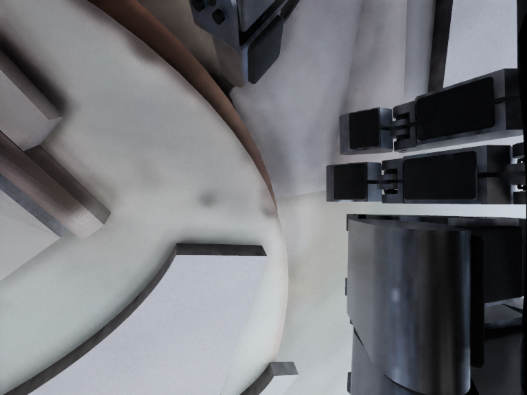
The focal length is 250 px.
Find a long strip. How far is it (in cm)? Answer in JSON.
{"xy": [64, 198], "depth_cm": 8.9}
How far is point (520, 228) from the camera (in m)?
0.071
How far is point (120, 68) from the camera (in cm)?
8.8
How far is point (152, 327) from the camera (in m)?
0.125
